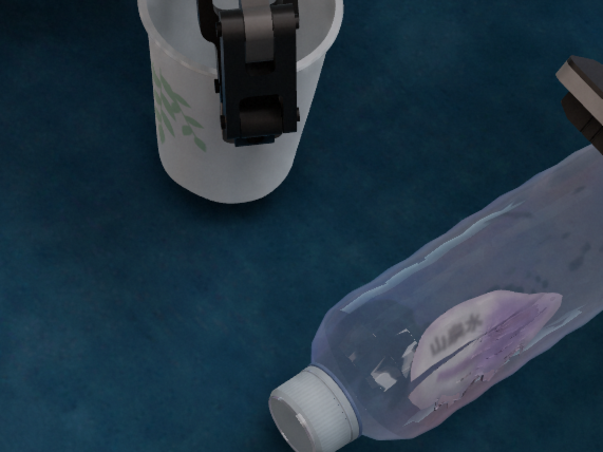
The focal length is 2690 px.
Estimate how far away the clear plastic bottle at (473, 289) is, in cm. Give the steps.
Real size ≈ 5.5 cm
Endpoints: (439, 236), (522, 365)
Apparent size = √((522 - 439)² + (365 - 236)²) = 153 px
Depth = focal length × real size / apparent size = 2690 × 5.5 / 153 = 96.7 cm
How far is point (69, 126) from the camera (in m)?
1.06
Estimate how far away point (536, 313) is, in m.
0.96
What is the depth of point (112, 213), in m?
1.04
